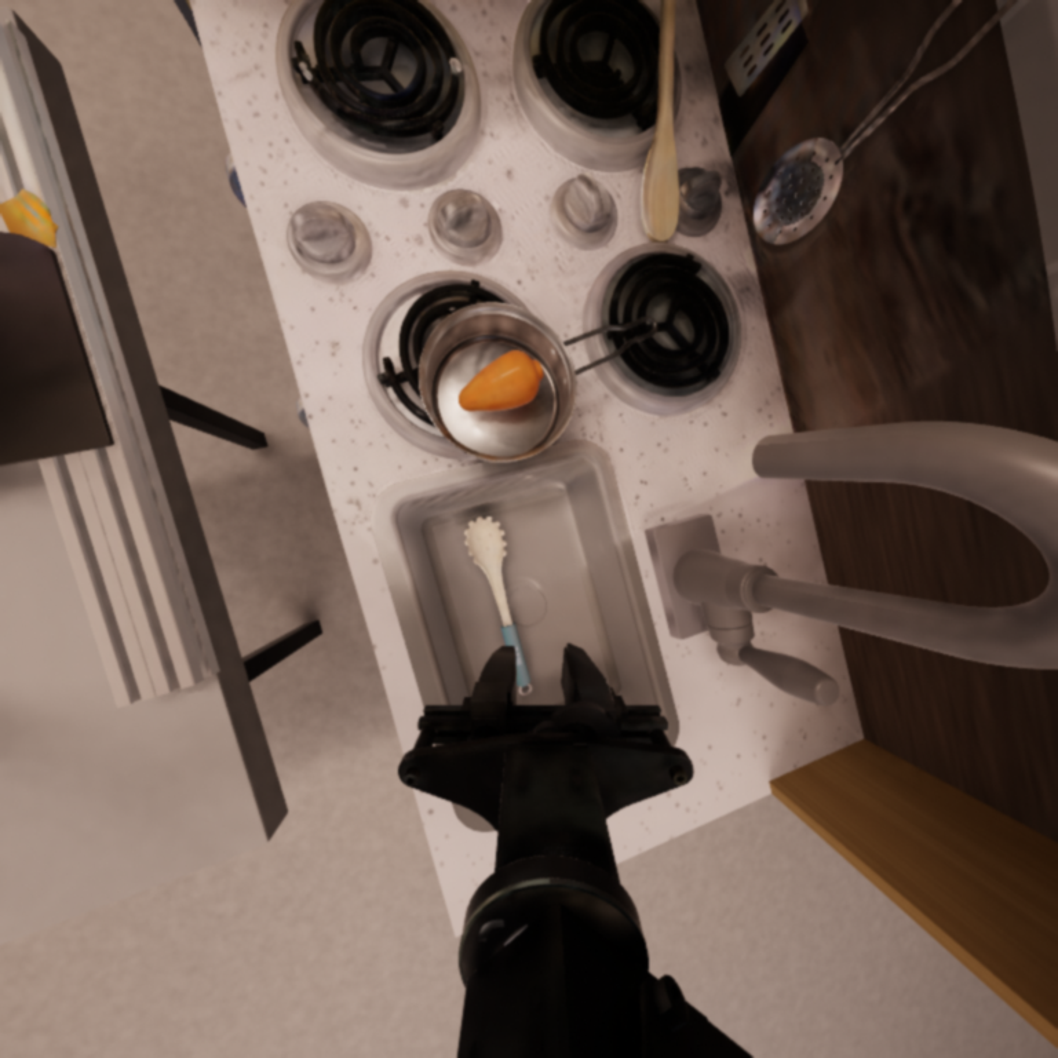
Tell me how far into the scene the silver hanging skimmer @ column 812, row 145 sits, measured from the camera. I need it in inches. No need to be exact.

around 8 inches

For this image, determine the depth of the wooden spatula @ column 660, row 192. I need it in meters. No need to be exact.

around 0.26 meters

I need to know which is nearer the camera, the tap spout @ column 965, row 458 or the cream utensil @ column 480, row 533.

the tap spout

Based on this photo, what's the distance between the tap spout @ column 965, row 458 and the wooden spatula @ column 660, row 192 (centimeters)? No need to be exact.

around 30 centimeters

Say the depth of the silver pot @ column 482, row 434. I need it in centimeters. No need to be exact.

around 22 centimeters

